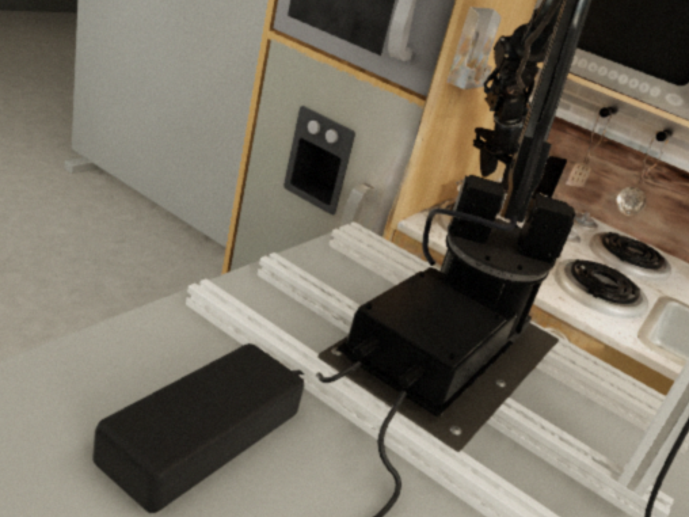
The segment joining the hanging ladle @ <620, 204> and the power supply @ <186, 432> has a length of eighty-seven centimetres.
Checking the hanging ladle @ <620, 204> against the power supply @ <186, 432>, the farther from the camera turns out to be the hanging ladle.
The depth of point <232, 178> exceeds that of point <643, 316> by ninety-four centimetres.
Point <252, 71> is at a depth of one hundred sixty-five centimetres.
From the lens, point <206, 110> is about one hundred seventy-nine centimetres away.
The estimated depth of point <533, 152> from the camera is fifty-three centimetres.
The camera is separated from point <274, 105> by one hundred four centimetres.
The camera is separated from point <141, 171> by two hundred two centimetres.
